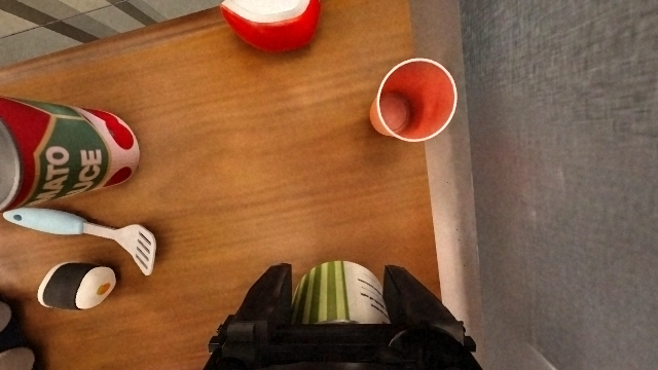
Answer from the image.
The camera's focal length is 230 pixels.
Query: I want to know how far the spot at (241, 327) is from the camera.
A: 5.4 cm
B: 8.2 cm
C: 18.5 cm
D: 12.3 cm
Result: B: 8.2 cm
Query: I need to know: is the sushi near (87, 281) over 10 cm from the camera?
A: Yes
B: No
Result: A: Yes
Query: What's the depth of the pink plastic cup near (403, 106) in this frame?
A: 24.8 cm
B: 17.3 cm
Result: B: 17.3 cm
Query: is the spot at (125, 46) further away than 40 cm from cam
A: Yes
B: No
Result: B: No
Query: Guess how far the spot at (360, 97) is from the lens.
A: 9.2 cm
B: 17.3 cm
C: 2.6 cm
D: 4.9 cm
Result: B: 17.3 cm
